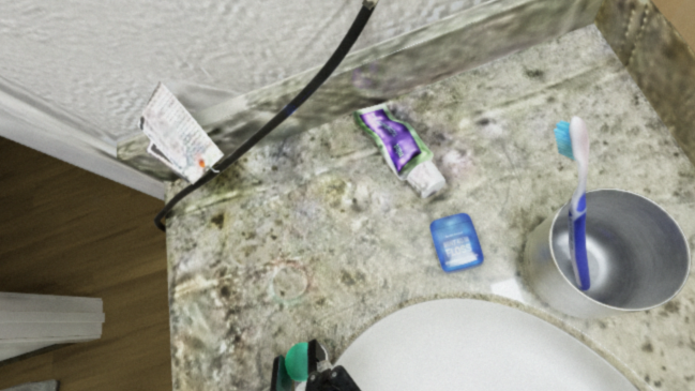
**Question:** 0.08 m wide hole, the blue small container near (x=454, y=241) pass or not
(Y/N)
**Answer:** Y

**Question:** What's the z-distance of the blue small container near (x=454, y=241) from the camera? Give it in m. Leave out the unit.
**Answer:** 0.359

